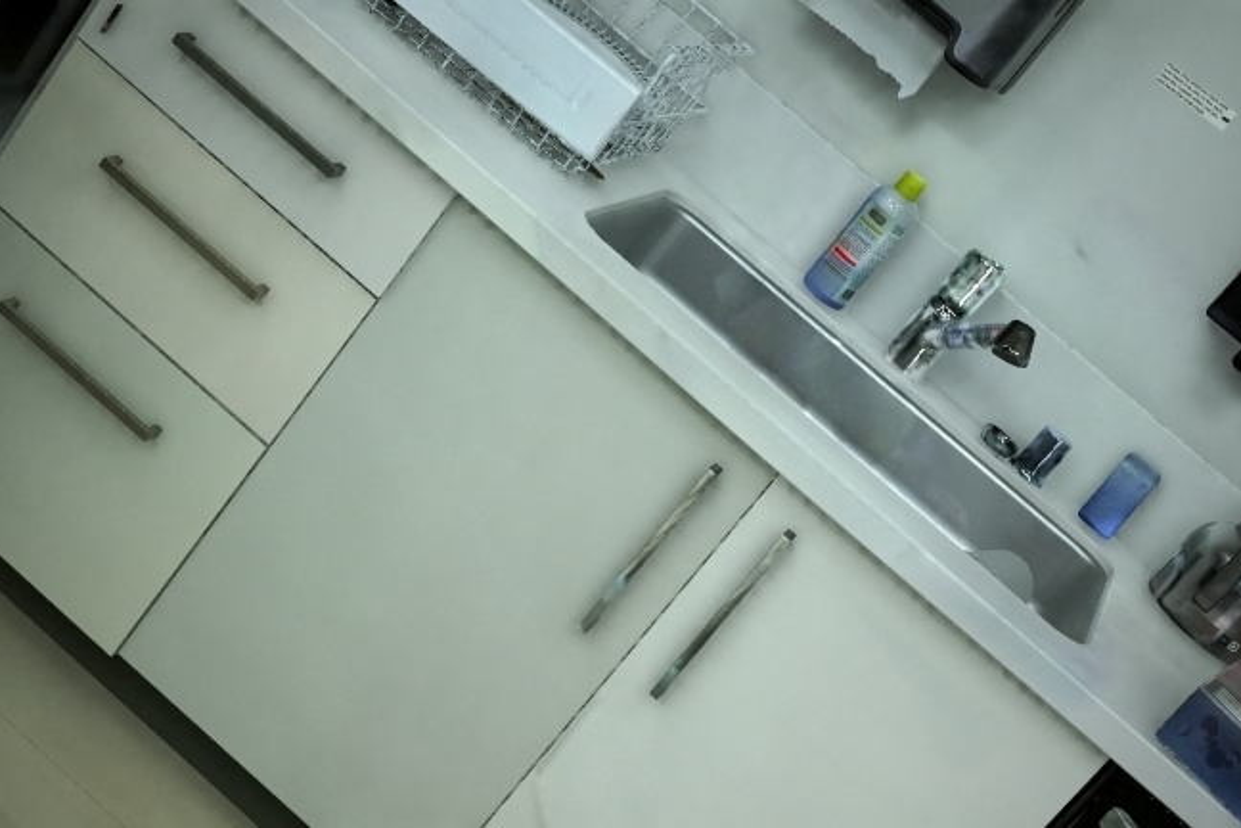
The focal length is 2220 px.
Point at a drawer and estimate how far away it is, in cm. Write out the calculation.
Location: (165, 253)
Edges: (26, 113), (325, 371)
Size in the image = √((325 − 26)² + (371 − 113)²) = 395 px
Real size ≈ 45.4 cm
Depth = focal length × real size / size in the image = 2220 × 45.4 / 395 = 255.2 cm
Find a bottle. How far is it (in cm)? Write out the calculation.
Location: (855, 257)
Edges: (818, 298), (918, 176)
Size in the image = √((918 − 818)² + (298 − 176)²) = 158 px
Real size ≈ 20.0 cm
Depth = focal length × real size / size in the image = 2220 × 20.0 / 158 = 281.0 cm
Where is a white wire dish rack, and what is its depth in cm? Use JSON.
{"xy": [518, 35], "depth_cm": 248.1}
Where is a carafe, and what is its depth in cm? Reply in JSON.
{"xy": [1222, 612], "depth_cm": 267.5}
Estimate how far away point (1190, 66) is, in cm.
274.7
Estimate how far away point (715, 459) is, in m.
2.362
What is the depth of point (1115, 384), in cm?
283.6
